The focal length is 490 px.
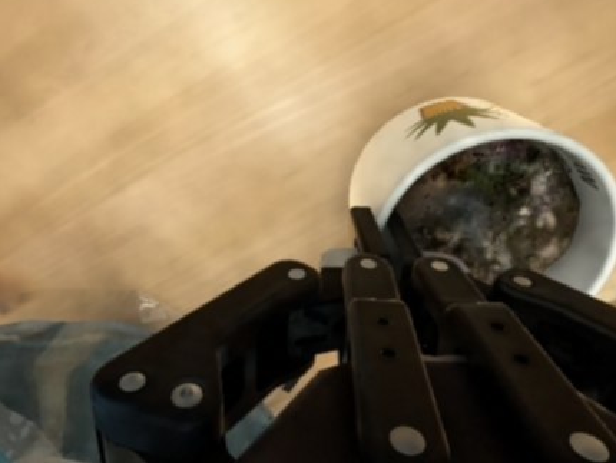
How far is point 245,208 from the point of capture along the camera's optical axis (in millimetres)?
246

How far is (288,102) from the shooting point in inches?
8.82

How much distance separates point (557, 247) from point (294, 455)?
144 millimetres

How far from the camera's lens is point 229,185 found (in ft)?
0.787

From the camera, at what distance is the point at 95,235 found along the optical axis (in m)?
0.247

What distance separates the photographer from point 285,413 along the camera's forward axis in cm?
8.5

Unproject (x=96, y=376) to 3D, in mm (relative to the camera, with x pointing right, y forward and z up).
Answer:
(-36, 83, -25)

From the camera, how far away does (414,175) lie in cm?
14.7

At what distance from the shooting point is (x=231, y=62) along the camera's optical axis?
21.5 cm

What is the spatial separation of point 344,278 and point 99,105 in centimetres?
16.1

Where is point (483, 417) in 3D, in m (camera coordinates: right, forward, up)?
(0.029, 0.085, -0.031)

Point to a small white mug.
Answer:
(406, 152)

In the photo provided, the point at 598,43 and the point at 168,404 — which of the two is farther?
the point at 598,43

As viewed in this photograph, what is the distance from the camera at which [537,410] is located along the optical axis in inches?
3.08

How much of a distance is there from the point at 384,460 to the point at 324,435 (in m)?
0.013

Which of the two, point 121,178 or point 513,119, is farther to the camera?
point 121,178

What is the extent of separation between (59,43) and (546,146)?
201mm

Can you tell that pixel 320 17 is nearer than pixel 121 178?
Yes
